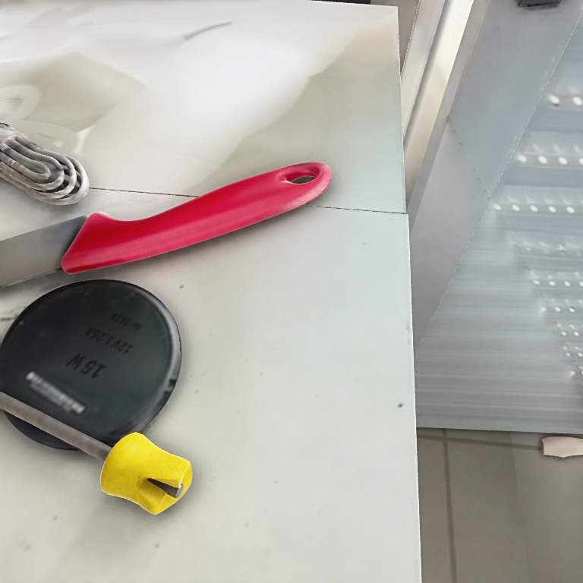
How much further from the lens than the bundled grey cord at x=39, y=174 is the spot at pixel x=452, y=376 (cm)? Leave out the unit.
72.6
How much further from the lens than the spot at pixel x=247, y=198 is the spot at pixel x=466, y=501 (cm)? Leave out the unit.
83.8
How much further from the lens than the spot at pixel x=54, y=324 is the spot at pixel x=427, y=277 (cm)? Leave out the unit.
45.1
How much further from the lens than the red handled kitchen knife at x=167, y=229 is the spot at pixel x=526, y=420 (cm)? Leave out the unit.
89.7
How much further from the lens than the yellow handled screwdriver at x=137, y=460 is the spot at pixel x=152, y=355 (cm)? Leave out the unit.
4.3
Between the yellow handled screwdriver at x=137, y=460 and the spot at pixel x=526, y=420, what's the distance (cm)? Leave out the unit.
114.8
How far are the red handled kitchen knife at x=167, y=229 and the spot at pixel x=247, y=198 from each other (cm)? Leave out the unit.
4.6
